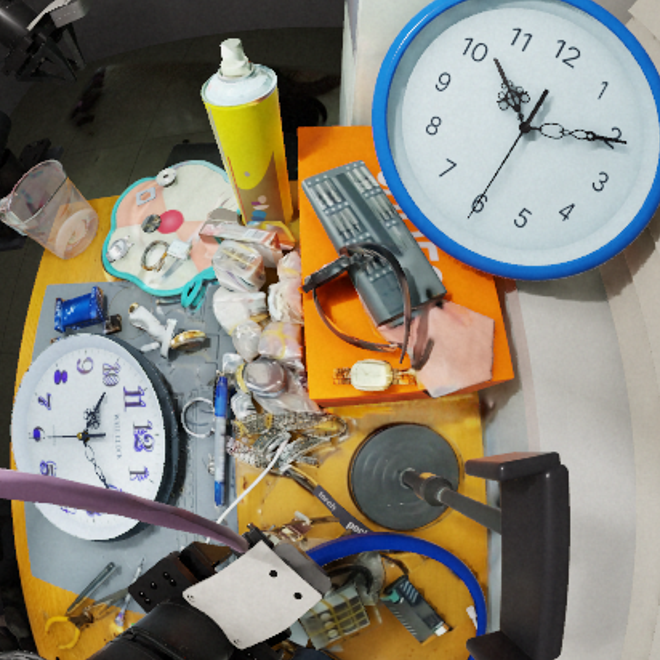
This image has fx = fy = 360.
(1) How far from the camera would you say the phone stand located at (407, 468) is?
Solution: 34 cm
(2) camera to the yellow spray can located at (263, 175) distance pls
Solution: 33 cm
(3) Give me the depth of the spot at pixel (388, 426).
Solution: 37 cm
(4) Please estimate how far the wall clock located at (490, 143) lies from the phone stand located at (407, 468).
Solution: 31 cm
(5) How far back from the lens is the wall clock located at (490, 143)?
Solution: 25 cm
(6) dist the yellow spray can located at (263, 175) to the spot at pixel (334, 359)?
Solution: 19 cm
